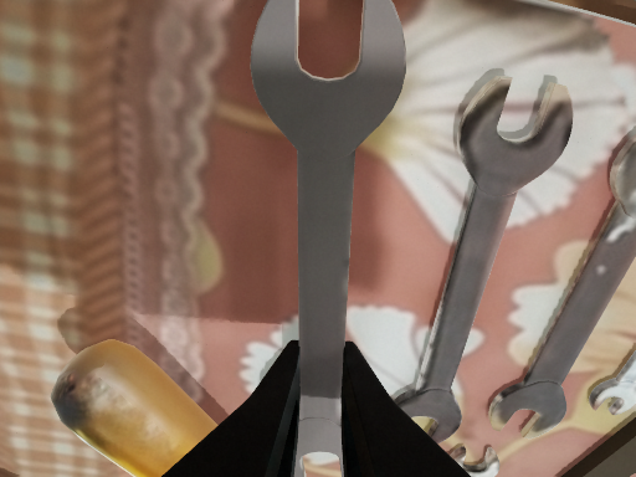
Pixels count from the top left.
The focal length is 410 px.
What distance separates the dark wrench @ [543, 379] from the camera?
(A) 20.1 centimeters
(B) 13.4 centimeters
B
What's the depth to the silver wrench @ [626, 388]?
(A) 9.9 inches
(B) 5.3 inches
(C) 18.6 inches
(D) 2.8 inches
B
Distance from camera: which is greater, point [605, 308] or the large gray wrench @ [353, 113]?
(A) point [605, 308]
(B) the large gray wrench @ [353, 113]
A
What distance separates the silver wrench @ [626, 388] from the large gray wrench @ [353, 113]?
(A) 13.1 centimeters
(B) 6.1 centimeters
A
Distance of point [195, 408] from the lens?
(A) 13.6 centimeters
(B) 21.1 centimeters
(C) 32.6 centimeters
A
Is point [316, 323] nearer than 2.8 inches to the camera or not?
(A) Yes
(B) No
B
